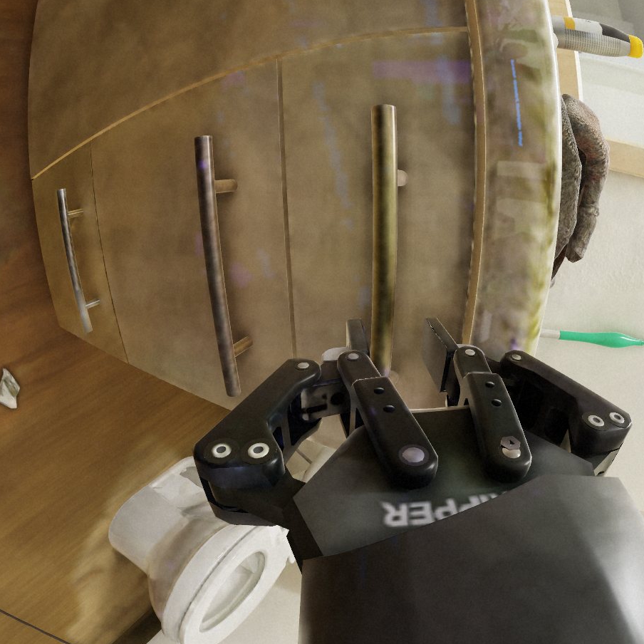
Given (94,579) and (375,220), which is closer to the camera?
(375,220)

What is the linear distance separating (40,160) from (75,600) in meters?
1.189

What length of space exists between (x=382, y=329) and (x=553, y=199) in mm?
107

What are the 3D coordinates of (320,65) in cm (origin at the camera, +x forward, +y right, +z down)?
(16.7, 0.0, -15.4)

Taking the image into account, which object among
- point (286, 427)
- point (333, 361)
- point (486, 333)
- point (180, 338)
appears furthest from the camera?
point (180, 338)

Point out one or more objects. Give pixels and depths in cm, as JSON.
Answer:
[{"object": "bottle", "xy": [570, 33], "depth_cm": 24.2}, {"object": "toilet seat", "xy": [273, 561], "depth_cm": 82.7}, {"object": "drawer", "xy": [83, 285], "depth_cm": 41.9}]

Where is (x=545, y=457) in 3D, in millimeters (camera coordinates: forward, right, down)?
(73, 60, 36)

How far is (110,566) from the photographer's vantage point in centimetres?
75.0

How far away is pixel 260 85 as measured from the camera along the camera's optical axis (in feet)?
0.621

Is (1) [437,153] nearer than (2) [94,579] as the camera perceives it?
Yes

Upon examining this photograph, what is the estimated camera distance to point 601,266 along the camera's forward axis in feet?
1.725

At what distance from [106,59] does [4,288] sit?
20.67 inches

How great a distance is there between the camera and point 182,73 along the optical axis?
0.212m

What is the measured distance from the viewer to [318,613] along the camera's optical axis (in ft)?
0.136

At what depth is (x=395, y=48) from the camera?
14.4cm

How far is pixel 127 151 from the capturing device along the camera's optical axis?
27.4 centimetres

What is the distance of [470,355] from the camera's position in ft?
0.399

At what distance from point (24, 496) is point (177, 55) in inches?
36.77
